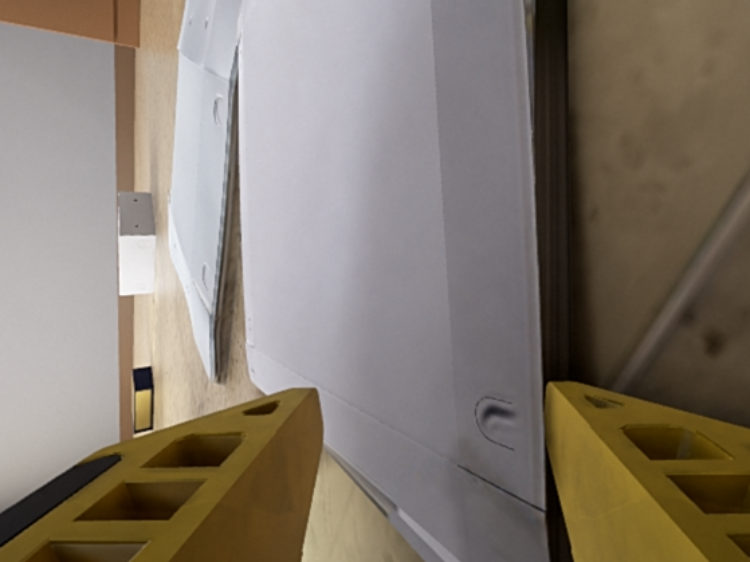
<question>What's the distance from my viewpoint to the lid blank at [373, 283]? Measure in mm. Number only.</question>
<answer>141</answer>
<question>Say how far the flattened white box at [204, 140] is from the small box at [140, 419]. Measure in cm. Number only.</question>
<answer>124.6</answer>
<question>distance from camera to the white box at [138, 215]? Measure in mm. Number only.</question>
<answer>1163</answer>
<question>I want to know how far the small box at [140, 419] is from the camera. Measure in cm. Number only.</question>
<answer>128.0</answer>
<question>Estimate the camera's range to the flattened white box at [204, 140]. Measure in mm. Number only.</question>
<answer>389</answer>
